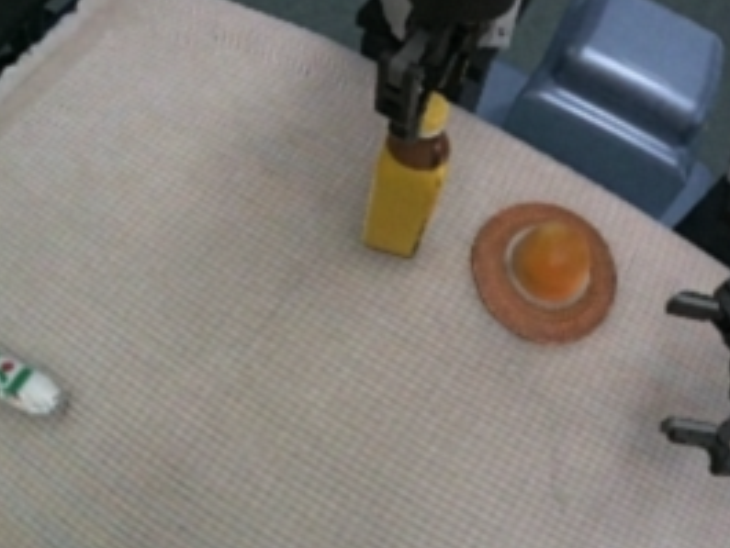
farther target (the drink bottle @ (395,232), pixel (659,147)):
pixel (659,147)
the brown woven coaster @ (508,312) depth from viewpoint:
62.8 cm
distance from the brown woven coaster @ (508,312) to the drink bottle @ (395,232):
13.7 cm
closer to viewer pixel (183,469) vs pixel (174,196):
pixel (183,469)
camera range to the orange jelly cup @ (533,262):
61.3 cm
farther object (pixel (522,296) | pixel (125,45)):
pixel (125,45)
